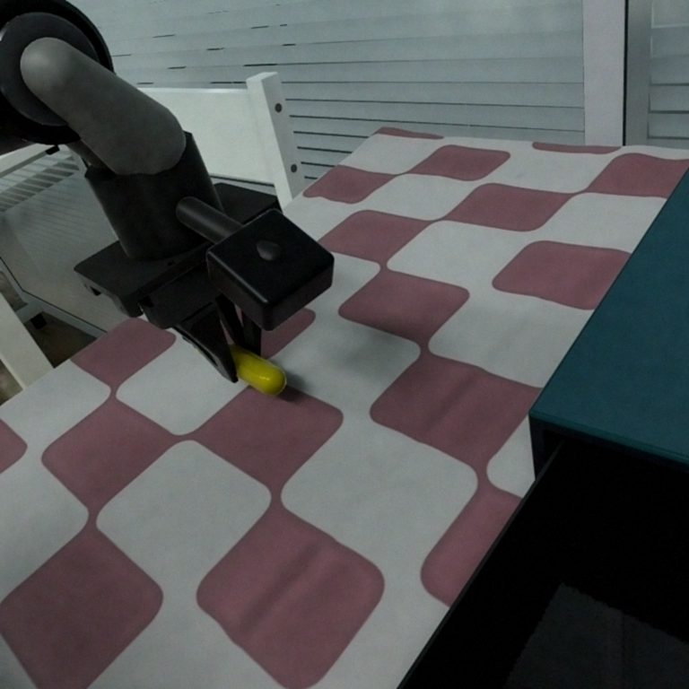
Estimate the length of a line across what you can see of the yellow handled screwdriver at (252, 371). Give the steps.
Actual span ≈ 1.8 cm
Opposite edges: (246, 382), (261, 357)
Span in pixels = √((261 − 246)² + (382 − 357)²) = 29 px
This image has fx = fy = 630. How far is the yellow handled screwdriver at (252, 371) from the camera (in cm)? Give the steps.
Distance = focal length × actual span / span in pixels = 630 × 1.8 / 29 = 39.1 cm
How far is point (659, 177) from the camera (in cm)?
49.6
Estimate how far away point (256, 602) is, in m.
0.293
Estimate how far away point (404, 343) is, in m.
0.416
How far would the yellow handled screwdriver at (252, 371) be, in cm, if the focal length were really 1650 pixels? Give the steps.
Distance = focal length × actual span / span in pixels = 1650 × 1.8 / 29 = 102.4 cm
